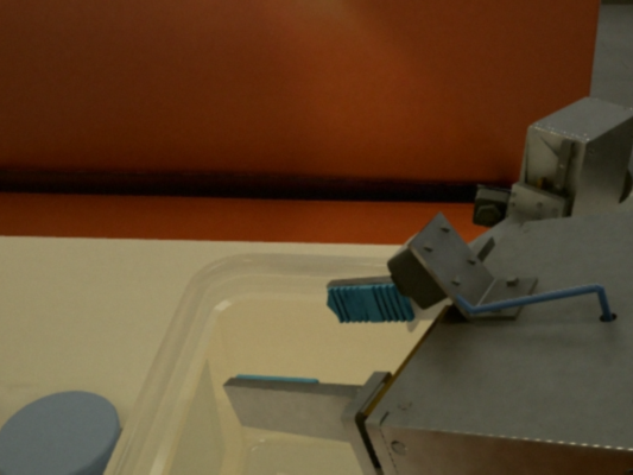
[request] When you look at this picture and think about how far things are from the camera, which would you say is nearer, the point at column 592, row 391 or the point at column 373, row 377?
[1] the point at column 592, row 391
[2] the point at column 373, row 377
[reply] [1]
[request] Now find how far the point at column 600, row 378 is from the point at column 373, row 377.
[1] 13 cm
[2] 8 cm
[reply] [2]
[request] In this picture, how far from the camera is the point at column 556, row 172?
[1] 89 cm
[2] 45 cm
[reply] [2]
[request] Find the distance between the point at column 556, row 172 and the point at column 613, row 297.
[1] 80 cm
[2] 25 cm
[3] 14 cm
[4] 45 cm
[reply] [2]
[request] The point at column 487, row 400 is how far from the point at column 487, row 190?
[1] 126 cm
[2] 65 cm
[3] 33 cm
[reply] [3]
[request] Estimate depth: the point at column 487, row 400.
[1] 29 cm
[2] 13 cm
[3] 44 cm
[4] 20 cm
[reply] [4]
